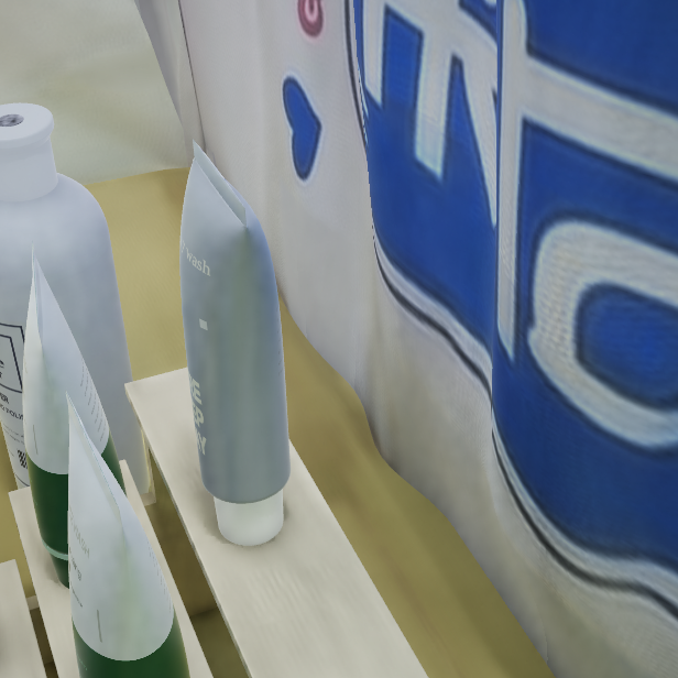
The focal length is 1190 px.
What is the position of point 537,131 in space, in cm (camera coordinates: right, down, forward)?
(5.3, -5.6, 32.0)

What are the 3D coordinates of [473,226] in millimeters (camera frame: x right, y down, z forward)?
(50, -42, 442)

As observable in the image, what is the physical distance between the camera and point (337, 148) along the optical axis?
59.6 cm

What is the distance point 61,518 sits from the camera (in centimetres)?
41.4

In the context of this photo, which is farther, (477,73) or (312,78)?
(312,78)

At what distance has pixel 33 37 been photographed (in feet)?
2.519

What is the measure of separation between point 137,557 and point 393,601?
24.8cm

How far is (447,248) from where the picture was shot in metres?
0.463

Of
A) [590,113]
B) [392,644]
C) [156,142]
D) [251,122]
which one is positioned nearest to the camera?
[590,113]

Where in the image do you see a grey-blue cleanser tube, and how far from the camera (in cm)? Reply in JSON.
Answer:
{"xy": [232, 395], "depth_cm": 36.0}

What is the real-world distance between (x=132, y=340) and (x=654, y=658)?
1.301ft

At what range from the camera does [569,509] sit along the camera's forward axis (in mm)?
392

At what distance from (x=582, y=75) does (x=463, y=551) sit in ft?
1.033

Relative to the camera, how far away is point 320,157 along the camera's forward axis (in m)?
0.611

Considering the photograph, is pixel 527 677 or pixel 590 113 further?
pixel 527 677

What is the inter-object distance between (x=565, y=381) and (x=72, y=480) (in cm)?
14.8

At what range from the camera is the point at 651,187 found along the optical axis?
0.300m

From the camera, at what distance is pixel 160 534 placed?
1.638ft
